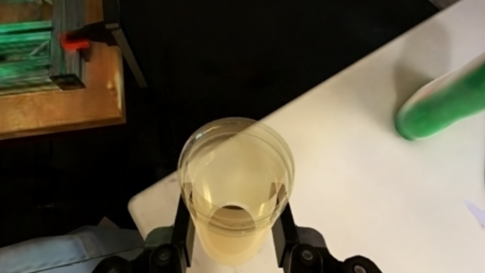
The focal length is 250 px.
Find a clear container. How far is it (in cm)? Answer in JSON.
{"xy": [217, 188], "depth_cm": 15.5}
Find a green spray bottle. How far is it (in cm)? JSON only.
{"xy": [433, 110], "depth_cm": 28.4}
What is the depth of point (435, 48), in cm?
37.6
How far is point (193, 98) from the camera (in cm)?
139.1
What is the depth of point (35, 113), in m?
0.423
